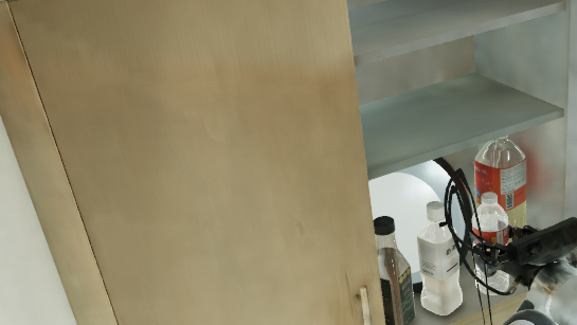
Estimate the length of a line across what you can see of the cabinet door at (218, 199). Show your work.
True size ~ 40.3 cm
Edge pixels: (84, 227), (367, 170)
Size in pixels = sqrt((367 - 84)**2 + (227 - 170)**2) = 289 px
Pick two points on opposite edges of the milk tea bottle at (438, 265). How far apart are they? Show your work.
True size ~ 7.2 cm
Edge pixels: (419, 267), (459, 264)
Size in pixels = sqrt((459 - 419)**2 + (267 - 264)**2) = 40 px
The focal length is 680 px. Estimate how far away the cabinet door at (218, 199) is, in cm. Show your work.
Distance from the camera = focal length * true size / size in pixels = 680 * 40.3 / 289 = 94.8 cm
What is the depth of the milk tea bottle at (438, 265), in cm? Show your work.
Distance from the camera = focal length * true size / size in pixels = 680 * 7.2 / 40 = 122.4 cm
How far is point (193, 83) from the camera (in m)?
0.87
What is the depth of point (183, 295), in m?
0.97
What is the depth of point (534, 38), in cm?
118.5
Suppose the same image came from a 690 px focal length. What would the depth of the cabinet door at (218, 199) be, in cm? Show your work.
Distance from the camera = focal length * true size / size in pixels = 690 * 40.3 / 289 = 96.2 cm
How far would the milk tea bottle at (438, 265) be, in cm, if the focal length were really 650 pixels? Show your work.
Distance from the camera = focal length * true size / size in pixels = 650 * 7.2 / 40 = 117.0 cm
